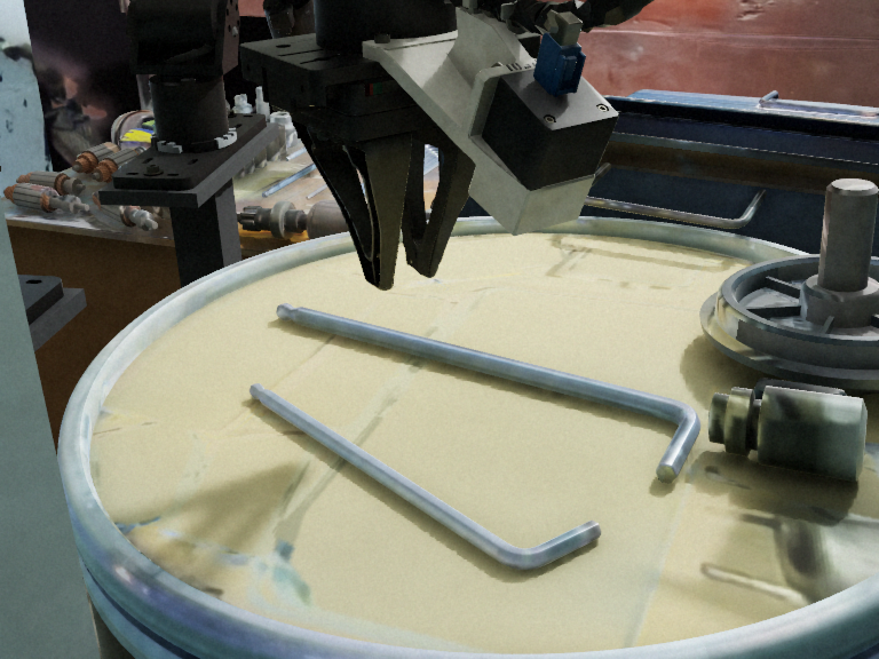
Q: how wide would u say the chuck located at (809, 422) is
A: around 31 millimetres
Q: Looking at this photo, what's the depth of the chuck located at (809, 422)?
A: around 416 millimetres
Q: What's the real length of the chuck located at (809, 422), longest dimension?
A: around 58 millimetres
Q: I'm trying to tell which is farther from the camera, the motor armature located at (73, 205) or the hex key located at (491, 547).
A: the motor armature
